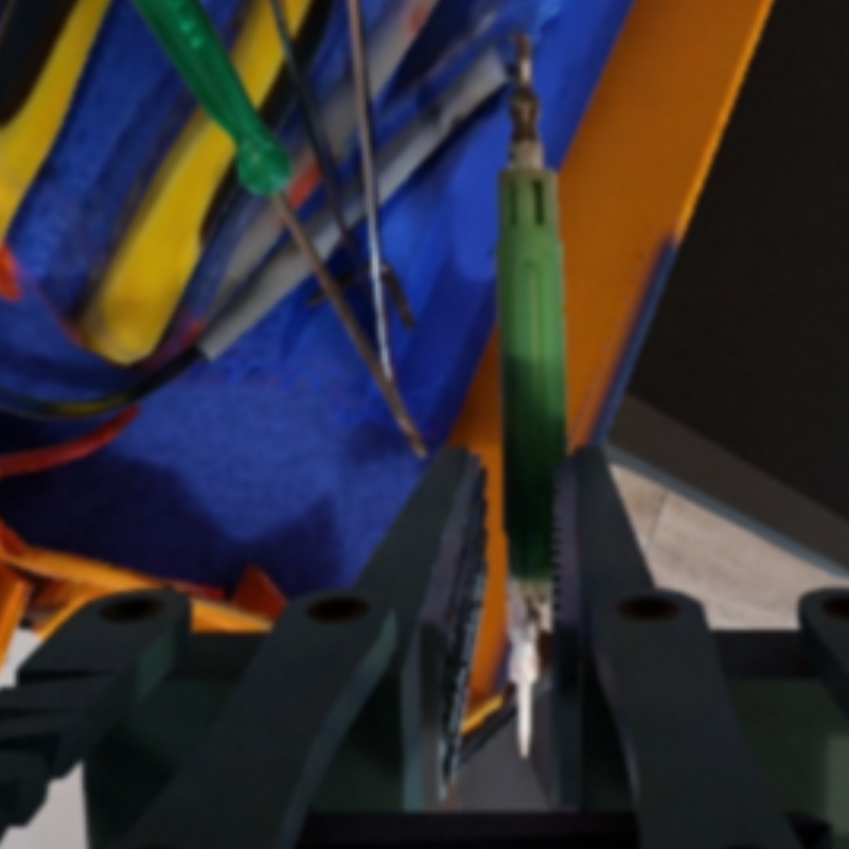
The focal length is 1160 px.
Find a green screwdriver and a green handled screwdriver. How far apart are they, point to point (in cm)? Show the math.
Green screwdriver: pixel (532, 446), depth: about 18.1 cm
Green handled screwdriver: pixel (192, 42), depth: about 21.6 cm
Gap across the image: about 9.6 cm
Depth gap = 21.6 - 18.1 = 3.5 cm
Total distance = sqrt(gap across the image^2 + depth gap^2) = sqrt(9.6^2 + 3.5^2) = 10.2 cm
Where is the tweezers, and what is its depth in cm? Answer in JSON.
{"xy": [319, 131], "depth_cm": 24.4}
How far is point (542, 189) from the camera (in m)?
0.179
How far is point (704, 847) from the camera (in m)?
0.075
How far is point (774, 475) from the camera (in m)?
0.511
